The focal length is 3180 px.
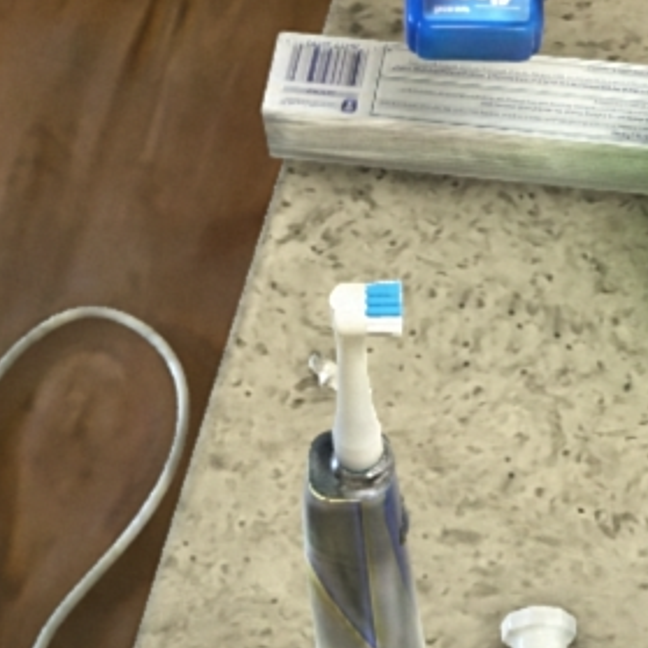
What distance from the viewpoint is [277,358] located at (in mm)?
1034

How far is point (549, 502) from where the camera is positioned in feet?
3.273

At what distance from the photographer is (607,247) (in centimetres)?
104.8

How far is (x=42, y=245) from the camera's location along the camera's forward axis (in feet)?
6.903

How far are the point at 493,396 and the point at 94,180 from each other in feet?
3.724

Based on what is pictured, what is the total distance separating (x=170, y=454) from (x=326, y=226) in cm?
95.6

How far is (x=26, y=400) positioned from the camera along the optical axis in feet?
6.692

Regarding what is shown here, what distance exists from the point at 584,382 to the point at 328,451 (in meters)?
0.226

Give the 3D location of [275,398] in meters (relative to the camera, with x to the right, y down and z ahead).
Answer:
(-0.016, 0.024, 1.026)

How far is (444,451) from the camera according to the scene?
101.0cm

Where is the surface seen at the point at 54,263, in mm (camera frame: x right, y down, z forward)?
(-177, -40, 2095)

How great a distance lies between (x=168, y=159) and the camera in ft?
7.003

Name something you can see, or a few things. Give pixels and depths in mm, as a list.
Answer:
- blue floss box (461, 8): 934 mm
- electric toothbrush (354, 584): 838 mm

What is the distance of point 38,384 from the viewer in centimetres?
204.6
